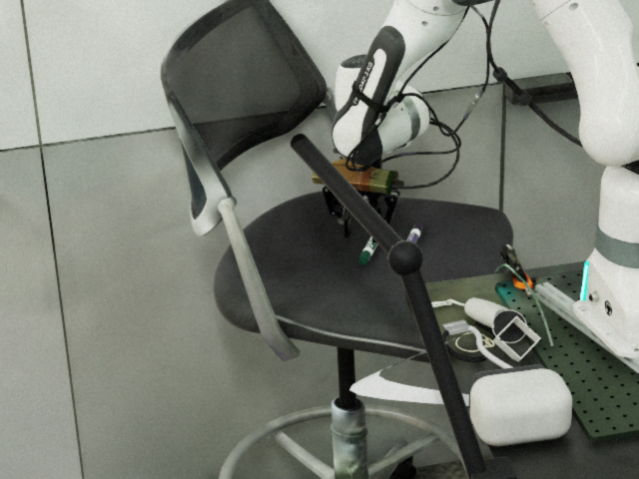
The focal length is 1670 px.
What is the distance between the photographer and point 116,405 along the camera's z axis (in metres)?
3.434

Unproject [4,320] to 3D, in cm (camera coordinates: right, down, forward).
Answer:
(-61.7, 15.9, 327.6)

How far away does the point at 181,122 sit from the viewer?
2732 millimetres

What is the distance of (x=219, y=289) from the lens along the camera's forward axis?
2954mm

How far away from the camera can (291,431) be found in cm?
357.6

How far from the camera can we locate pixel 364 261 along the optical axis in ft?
9.813

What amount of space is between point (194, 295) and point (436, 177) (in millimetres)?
543

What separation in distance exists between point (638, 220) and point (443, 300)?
38.0 centimetres

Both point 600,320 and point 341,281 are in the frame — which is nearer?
point 600,320

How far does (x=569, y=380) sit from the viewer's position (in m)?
2.492

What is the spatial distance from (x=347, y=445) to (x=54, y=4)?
99.5cm

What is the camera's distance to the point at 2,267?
10.563ft

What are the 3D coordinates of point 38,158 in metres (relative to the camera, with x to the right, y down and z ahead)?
(-0.526, -0.152, 3.130)

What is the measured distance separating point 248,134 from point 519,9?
58.6 cm

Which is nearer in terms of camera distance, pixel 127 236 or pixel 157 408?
pixel 127 236

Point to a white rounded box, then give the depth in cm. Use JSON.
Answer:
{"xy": [535, 399], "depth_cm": 233.3}

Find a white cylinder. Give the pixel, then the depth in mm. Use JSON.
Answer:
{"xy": [494, 316], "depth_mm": 2614}

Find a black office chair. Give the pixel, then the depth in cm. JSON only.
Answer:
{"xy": [249, 84], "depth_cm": 309.6}

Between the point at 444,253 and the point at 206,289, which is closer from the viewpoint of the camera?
the point at 444,253

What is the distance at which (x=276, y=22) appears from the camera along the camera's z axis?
3094mm
